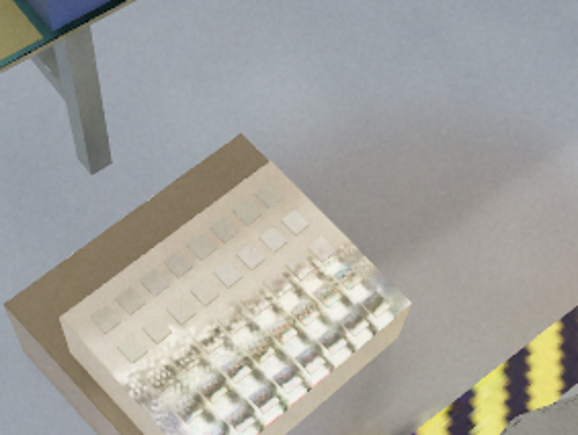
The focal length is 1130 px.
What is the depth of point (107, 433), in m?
1.581
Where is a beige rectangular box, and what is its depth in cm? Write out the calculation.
Position in the image: (78, 337)
Opposite edges: (127, 415), (339, 231)
Span in the image = √((339 − 127)² + (415 − 231)²) = 281 px
Physical span ≈ 36.6 cm
Distance from the camera = focal length × physical span / span in the image = 1130 × 36.6 / 281 = 147.2 cm
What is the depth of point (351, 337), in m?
1.453
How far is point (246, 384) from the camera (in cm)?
140.8
